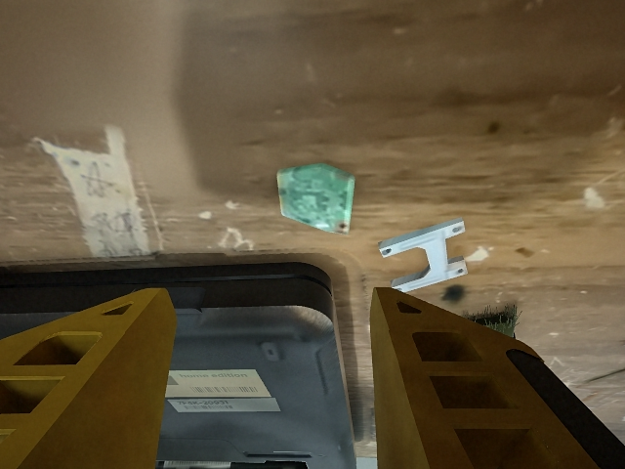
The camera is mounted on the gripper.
Q1. So how far away from us is the green polygonal slab at (308,193) in this picture (metres)? Digits only.
A1. 0.127

Q2. So how far away from us is the small silver bracket at (437,271) in this picture (metres)? Digits only.
A2. 0.153

Q3. So how far away from us is the surface at (458,331) in this picture (metres)? Digits only.
A3. 0.072

Q4. So how far away from us is the surface at (583,354) in this picture (metres)? Digits only.
A4. 0.201

